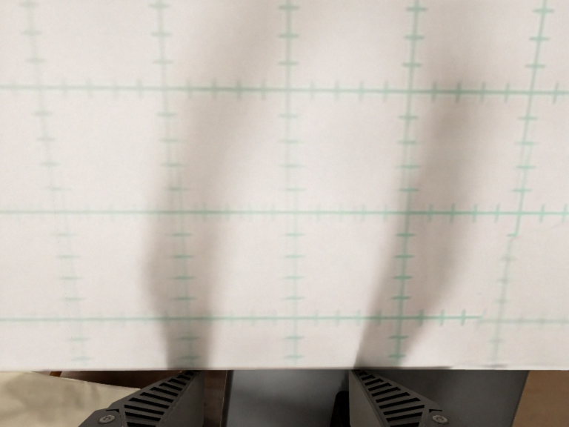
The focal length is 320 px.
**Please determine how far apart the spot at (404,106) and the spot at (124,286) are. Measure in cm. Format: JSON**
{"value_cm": 14.1}

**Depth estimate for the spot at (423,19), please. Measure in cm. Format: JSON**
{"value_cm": 12.1}

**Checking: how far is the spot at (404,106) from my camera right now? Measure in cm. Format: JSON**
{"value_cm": 12.7}

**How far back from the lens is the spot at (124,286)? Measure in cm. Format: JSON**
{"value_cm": 13.8}

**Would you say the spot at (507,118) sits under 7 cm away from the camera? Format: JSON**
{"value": false}

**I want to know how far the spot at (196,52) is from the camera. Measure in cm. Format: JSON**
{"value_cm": 12.2}

